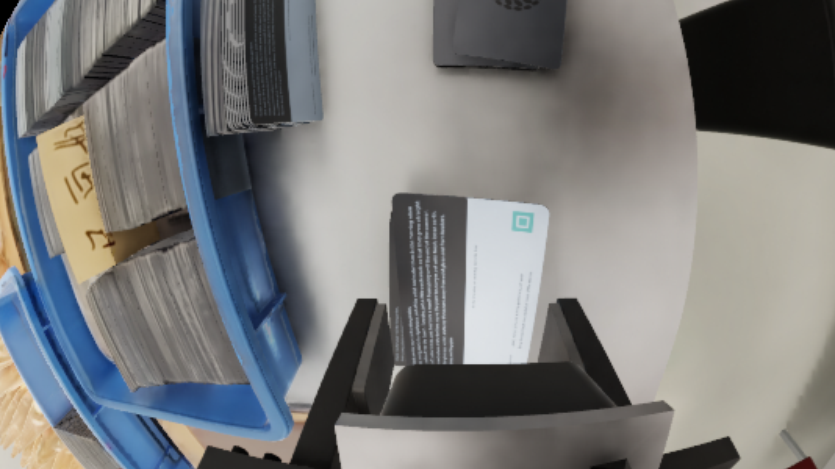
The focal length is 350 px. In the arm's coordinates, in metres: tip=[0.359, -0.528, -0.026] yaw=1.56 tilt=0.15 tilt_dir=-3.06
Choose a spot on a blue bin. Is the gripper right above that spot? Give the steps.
Blue bin: at (144, 440)
Spot straight below the gripper: (466, 306)
Offset right in the picture ≈ -0.346 m
Offset up in the picture ≈ -0.203 m
Picture right, in the arm's axes = (cos(yaw), sin(yaw)) = (cos(1.56), sin(1.56)) = (0.011, 1.000)
Picture up, in the arm's axes = (-sin(yaw), cos(yaw)) = (-1.000, 0.011)
Move = offset right × picture right + offset up × picture up = -0.346 × (0.011, 1.000) + (-0.203) × (-1.000, 0.011) = (0.199, -0.348) m
Goal = tip + move = (0.359, -0.528) + (0.199, -0.348) = (0.558, -0.876) m
Length of the move = √(0.199² + (-0.348)²) = 0.401 m
Lined up (within 0.02 m)? 0.401 ≥ 0.02, so no
